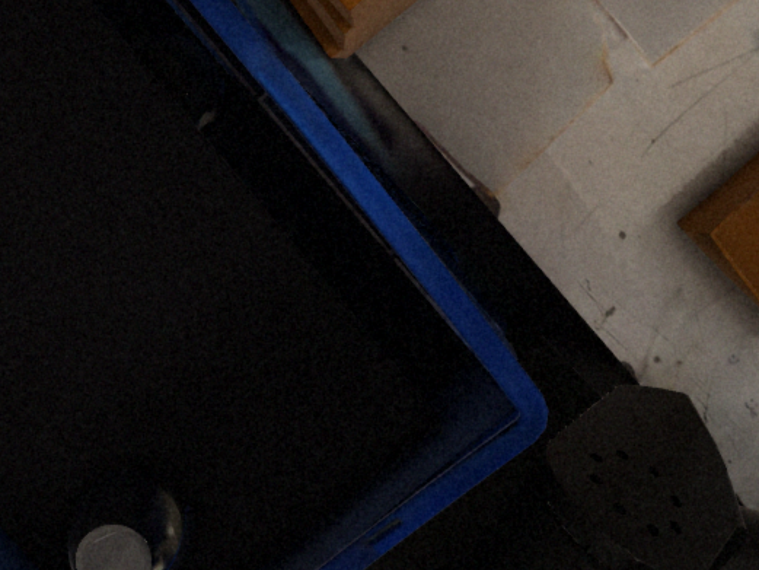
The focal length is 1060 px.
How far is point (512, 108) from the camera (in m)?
0.79
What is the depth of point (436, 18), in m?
0.78
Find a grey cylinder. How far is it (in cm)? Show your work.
Location: (124, 550)
Edges: (68, 534), (195, 534)
Size in pixels = 195 - 68 = 127 px
Actual size ~ 8.6 cm
Distance from the camera = focal length * actual size / size in pixels = 1060 * 8.6 / 127 = 71.8 cm
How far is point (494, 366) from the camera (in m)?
0.66
